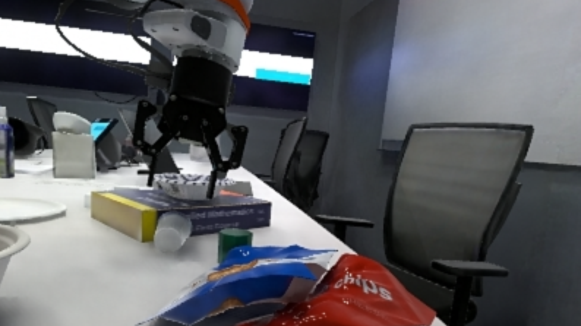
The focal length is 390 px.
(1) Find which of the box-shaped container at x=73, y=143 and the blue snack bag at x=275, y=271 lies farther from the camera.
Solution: That's the box-shaped container.
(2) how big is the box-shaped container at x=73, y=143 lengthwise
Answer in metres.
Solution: Approximately 0.183 m.
